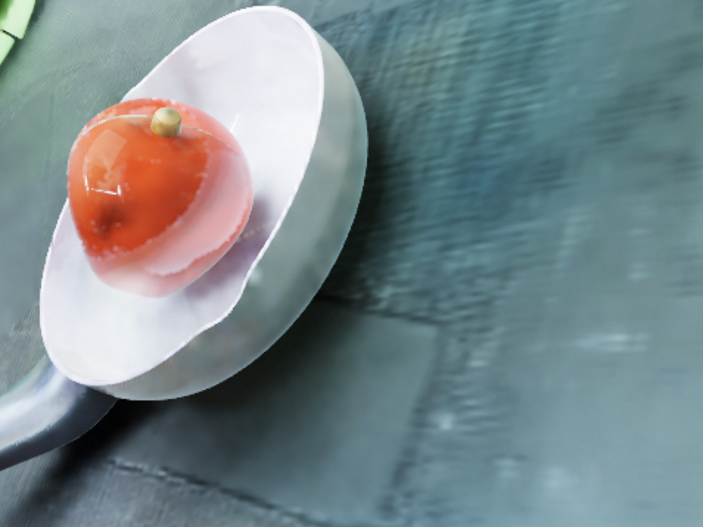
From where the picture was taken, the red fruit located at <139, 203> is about 293 millimetres away.
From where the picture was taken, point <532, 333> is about 241 millimetres away.
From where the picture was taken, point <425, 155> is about 292 millimetres away.
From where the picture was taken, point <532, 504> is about 221 millimetres away.
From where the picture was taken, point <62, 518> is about 330 millimetres away.
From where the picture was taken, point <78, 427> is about 323 millimetres away.
